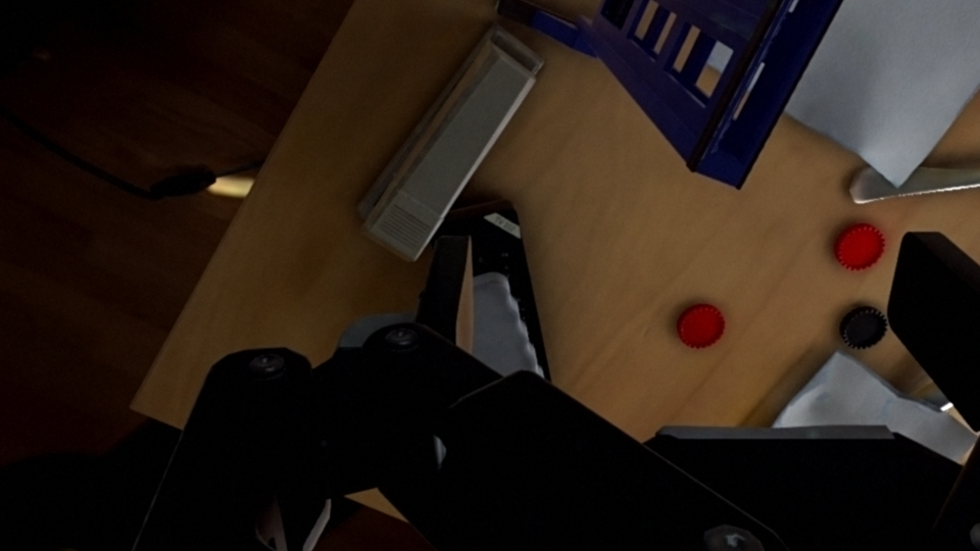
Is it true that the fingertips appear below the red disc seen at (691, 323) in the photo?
No.
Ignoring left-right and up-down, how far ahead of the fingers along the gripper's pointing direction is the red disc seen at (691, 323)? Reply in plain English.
In the gripper's forward direction, the gap from the tips to the red disc seen at (691, 323) measures 12.1in.
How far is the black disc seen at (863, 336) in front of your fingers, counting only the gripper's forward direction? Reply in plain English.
The black disc seen at (863, 336) lies ahead of the gripper tips, along the gripper axis, by 12.6in.
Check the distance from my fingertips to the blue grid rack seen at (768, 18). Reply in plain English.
The distance separating the blue grid rack seen at (768, 18) from the fingertips is 3.1in.
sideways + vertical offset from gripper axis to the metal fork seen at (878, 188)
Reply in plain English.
The sideways and vertical offset from the gripper's axis to the metal fork seen at (878, 188) is 7.7in to the right and 4.4in down.
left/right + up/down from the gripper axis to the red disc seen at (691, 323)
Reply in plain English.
The in-plane displacement from the gripper axis to the red disc seen at (691, 323) amounts to 3.2in to the right and 8.1in down.
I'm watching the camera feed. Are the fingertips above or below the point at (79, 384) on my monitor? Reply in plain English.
In the photo, the fingertips are above the point at (79, 384).
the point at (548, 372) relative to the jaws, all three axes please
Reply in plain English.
I can touch the point at (548, 372) with my fingertips by moving 0.6in to the left, 8.8in down and 10.9in forward.
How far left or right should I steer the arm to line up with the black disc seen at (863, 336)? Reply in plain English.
The horizontal offset in the image from the tool tip to the black disc seen at (863, 336) is 8.0in to the right.
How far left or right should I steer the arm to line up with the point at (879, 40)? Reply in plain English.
Measured sideways from the fingers, the position of the point at (879, 40) is 6.9in to the right.
